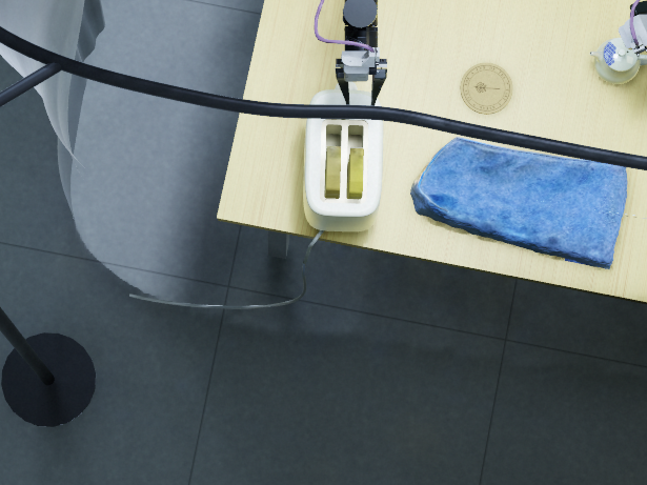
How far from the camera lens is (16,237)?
5.29 m

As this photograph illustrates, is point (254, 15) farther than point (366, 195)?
Yes

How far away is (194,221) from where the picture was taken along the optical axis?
17.400 feet

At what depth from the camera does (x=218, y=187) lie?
531.7cm

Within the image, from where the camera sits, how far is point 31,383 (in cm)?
522.8

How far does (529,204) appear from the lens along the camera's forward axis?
4.53m

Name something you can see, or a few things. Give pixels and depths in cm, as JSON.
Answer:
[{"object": "round coaster", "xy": [485, 94], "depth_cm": 458.7}, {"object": "bread slice", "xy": [354, 177], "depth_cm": 434.2}, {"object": "folded blue towel", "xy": [474, 174], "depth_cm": 455.5}, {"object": "white teapot", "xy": [604, 71], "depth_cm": 456.4}]

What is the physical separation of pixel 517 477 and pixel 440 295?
41.8 centimetres

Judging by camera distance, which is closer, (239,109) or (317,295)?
(239,109)

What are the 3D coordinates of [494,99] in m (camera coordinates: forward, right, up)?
(4.586, 0.317, 0.264)

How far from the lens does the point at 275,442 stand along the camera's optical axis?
205.82 inches

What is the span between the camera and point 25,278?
5276 mm

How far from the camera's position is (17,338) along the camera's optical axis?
4.50m

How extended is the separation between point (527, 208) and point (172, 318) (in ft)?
3.42

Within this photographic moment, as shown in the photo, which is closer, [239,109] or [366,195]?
[239,109]

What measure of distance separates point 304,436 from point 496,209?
0.92m

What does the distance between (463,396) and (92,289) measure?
0.82 meters

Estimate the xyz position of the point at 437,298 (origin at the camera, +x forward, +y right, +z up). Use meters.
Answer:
(5.286, 0.242, -0.119)
